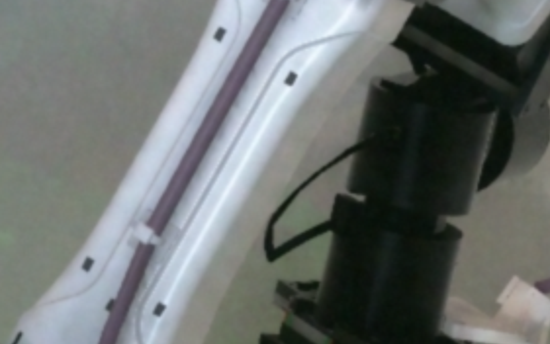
Query: At what distance from the camera does pixel x=504, y=34 appear, in centimetres? Format: JSON
Result: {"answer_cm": 195}
Query: Which is the more distant of pixel x=100, y=305 and pixel x=118, y=77? Format: JSON
Result: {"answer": "pixel x=118, y=77"}
Query: Tell me how far into the scene pixel x=14, y=18 sits, measured from the camera. (Unit: centimetres) Format: JSON
Result: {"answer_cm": 205}
Query: Find the depth of pixel x=429, y=32. (Unit: centimetres) Format: JSON
Result: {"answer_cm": 201}
Query: Camera distance of pixel x=273, y=149, in centimetres? Format: JSON
Result: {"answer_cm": 175}
Query: Estimate, in the real 3D scene, the distance from pixel x=118, y=77 to pixel x=543, y=331. (Unit: centimetres) Format: JSON
Result: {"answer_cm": 23}
Query: What's the length of the vector from pixel x=504, y=34 to pixel x=273, y=149, in centimetres? Format: JSON
Result: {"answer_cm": 23}
Query: Where along the depth axis is pixel x=543, y=331, counting from the camera, in centimetres? Format: JSON
Result: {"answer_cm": 210}
